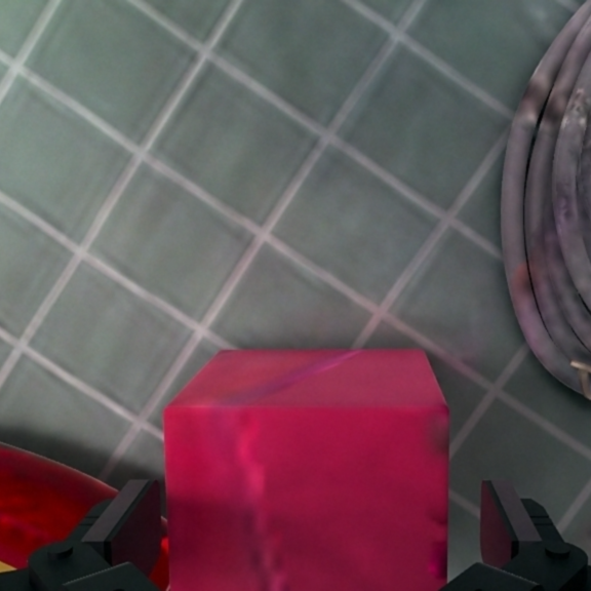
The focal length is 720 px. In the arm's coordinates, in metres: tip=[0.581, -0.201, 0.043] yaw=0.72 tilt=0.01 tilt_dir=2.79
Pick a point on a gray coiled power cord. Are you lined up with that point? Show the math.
Gray coiled power cord: at (555, 217)
Going straight down, the gripper lands at: (329, 439)
Error right in the picture ≈ 0.073 m
Error up in the picture ≈ 0.077 m
Picture right, in the arm's axes = (cos(yaw), sin(yaw)) = (cos(0.72), sin(0.72)) = (0.752, 0.659)
Picture up, in the arm's axes = (-sin(yaw), cos(yaw)) = (-0.659, 0.752)
Move = error right * picture right + error up * picture up = 0.073 * (0.752, 0.659) + 0.077 * (-0.659, 0.752) = (0.004, 0.106) m
Target = tip + move = (0.581, -0.201) + (0.004, 0.106) = (0.585, -0.095) m
Distance to move = sqrt(0.004^2 + 0.106^2) = 0.106 m
Lined up (within 0.02 m)? 0.106 >= 0.02, so no
